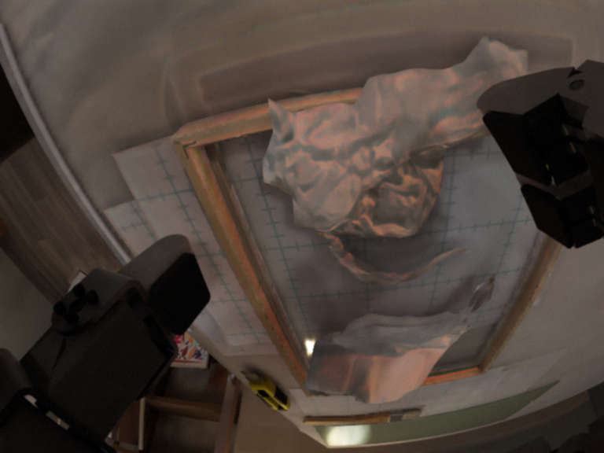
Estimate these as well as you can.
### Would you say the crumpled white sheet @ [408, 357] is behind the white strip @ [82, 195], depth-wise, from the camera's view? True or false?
True

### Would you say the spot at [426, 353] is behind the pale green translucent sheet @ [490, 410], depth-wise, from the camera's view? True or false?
False

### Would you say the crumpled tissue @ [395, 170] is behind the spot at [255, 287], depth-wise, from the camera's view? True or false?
False

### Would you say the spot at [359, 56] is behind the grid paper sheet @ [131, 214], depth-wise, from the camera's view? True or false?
False

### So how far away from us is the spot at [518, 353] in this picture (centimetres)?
28.7

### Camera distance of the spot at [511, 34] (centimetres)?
9.1

